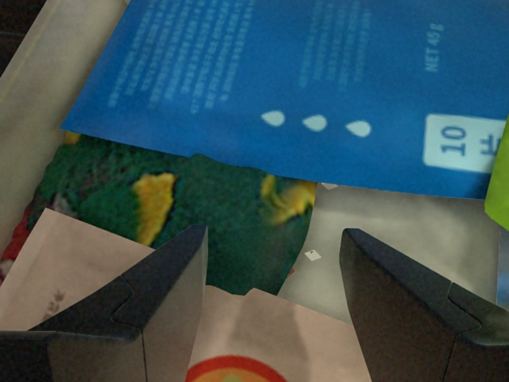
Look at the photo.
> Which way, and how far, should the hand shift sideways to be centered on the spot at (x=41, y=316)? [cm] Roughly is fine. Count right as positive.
-7
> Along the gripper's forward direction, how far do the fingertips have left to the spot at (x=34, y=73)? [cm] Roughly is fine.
6
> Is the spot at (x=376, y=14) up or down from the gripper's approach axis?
up
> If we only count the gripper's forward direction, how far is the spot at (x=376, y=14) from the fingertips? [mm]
79
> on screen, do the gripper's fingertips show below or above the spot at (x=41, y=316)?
Above
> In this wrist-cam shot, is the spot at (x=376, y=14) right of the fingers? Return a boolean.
True
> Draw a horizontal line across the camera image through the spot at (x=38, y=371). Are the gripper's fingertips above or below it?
Above
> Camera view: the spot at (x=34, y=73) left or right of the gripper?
left
